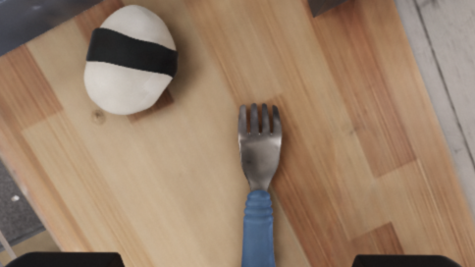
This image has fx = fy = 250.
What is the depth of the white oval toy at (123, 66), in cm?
12.4
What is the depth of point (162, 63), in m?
0.122
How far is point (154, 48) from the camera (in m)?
0.118
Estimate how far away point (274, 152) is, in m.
0.145
